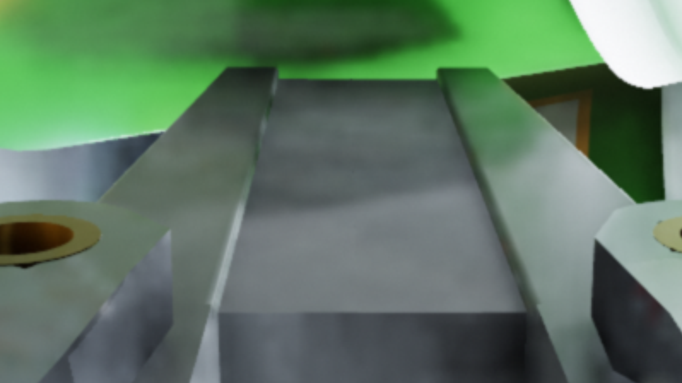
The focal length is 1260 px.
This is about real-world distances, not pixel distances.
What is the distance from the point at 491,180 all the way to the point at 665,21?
0.035 m

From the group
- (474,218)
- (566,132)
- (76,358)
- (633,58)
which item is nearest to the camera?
(76,358)

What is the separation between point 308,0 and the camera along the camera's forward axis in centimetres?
10.6

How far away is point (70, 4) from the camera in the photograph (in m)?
0.111

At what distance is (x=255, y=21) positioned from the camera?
0.110 meters

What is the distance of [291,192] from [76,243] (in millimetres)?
29

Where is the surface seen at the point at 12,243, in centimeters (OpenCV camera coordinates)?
(-1.3, 0.2, 4.9)

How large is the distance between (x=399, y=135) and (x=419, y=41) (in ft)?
0.082

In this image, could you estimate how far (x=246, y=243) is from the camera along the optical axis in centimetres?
6.5

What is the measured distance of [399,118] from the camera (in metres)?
0.094

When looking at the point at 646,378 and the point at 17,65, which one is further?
the point at 17,65

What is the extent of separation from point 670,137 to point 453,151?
0.054m

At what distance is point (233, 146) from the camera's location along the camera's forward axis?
0.082 metres

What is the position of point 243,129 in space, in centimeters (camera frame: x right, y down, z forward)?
(-0.7, -0.4, 8.6)

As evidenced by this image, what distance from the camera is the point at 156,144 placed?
0.082m

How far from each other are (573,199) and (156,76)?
2.35 inches

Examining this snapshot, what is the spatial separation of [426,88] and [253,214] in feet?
0.125

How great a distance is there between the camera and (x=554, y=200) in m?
0.069

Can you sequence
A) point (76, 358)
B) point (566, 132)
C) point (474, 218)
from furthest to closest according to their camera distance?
point (566, 132)
point (474, 218)
point (76, 358)

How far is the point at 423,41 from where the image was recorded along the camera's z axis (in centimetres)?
11.1

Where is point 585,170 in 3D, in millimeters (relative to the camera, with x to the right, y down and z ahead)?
(15, -1, 76)

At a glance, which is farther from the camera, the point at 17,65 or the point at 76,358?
the point at 17,65
